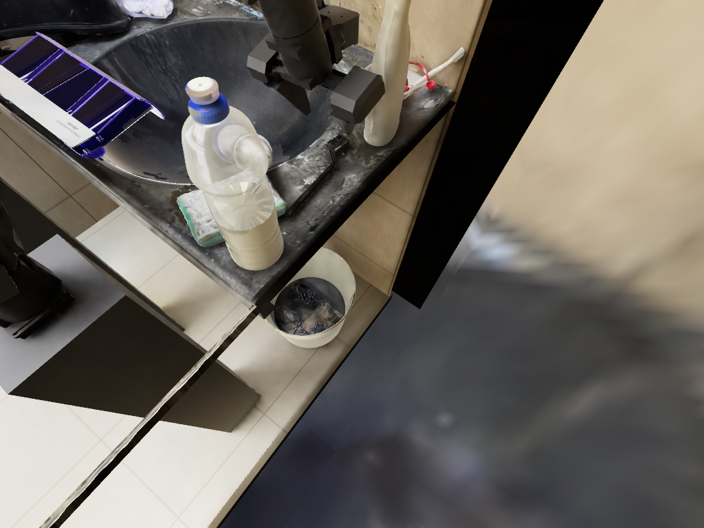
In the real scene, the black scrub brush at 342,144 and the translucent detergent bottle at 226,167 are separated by twenty-eight centimetres, point to point.
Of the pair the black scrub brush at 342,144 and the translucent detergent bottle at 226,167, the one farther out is the black scrub brush.
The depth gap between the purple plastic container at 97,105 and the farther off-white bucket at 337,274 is seventy centimetres.
